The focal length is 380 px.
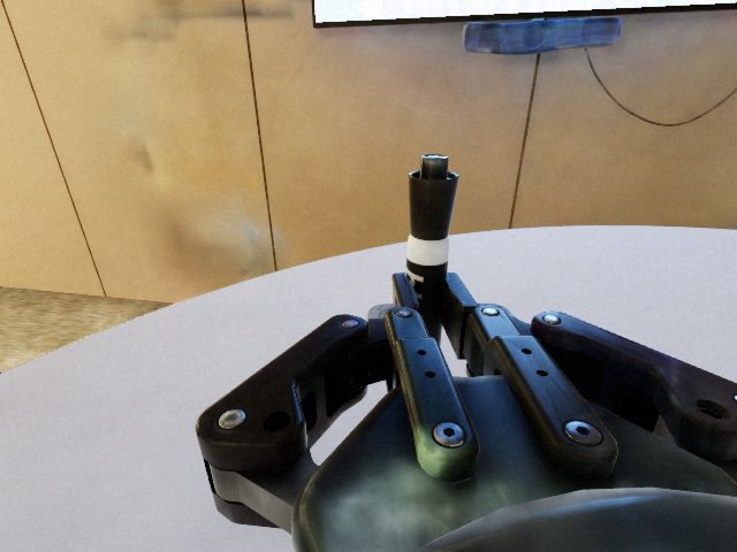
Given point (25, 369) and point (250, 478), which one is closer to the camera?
point (250, 478)

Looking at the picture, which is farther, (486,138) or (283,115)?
(283,115)

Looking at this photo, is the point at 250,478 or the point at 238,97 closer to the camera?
the point at 250,478

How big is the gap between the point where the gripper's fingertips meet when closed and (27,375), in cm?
26.8

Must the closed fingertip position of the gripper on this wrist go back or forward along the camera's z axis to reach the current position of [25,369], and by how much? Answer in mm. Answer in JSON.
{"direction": "forward", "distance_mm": 86}

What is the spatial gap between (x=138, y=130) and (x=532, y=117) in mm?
1395

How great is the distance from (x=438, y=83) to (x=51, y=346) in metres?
1.715

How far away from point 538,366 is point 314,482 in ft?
0.187

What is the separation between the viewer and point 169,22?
1245 millimetres

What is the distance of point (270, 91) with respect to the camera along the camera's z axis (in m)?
1.282

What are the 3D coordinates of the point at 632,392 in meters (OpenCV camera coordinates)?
(0.077, 0.034, 0.111)

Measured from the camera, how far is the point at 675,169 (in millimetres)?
1169

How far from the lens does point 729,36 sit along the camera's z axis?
101.3cm

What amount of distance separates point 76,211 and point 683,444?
6.797 feet

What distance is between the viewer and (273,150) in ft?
4.485

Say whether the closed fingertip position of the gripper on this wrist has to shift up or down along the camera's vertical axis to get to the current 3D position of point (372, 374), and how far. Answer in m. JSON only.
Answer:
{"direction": "down", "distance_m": 0.023}

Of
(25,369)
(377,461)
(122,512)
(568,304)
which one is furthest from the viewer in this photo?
(568,304)

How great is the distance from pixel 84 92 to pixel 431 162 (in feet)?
5.818

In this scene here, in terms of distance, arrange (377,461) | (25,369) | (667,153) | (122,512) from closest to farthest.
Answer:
(377,461) < (122,512) < (25,369) < (667,153)

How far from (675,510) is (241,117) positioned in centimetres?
150.3

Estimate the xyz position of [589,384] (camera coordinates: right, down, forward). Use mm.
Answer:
(69, 34, 119)

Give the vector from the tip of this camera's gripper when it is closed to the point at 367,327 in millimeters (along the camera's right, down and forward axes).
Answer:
(-24, 8, -51)

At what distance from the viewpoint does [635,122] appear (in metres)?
1.135

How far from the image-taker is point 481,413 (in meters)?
0.085

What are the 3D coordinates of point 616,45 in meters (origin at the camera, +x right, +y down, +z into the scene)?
(0.695, -0.647, 1.064)

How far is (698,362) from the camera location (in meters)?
0.258

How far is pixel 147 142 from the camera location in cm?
144.0
